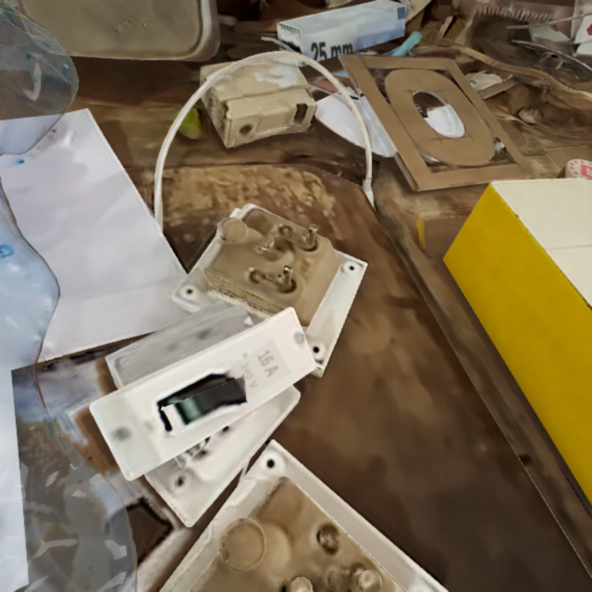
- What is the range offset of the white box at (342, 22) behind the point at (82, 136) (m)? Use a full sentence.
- Compared with the point at (82, 136), the white box at (342, 22) is farther from the lens by 0.071 meters.
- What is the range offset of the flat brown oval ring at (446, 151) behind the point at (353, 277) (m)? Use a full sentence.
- Compared with the point at (353, 277), the flat brown oval ring at (446, 151) is farther from the lens by 0.095 meters.
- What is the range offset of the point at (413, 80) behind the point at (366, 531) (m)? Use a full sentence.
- Compared with the point at (366, 531), the point at (413, 80) is farther from the lens by 0.190 meters.
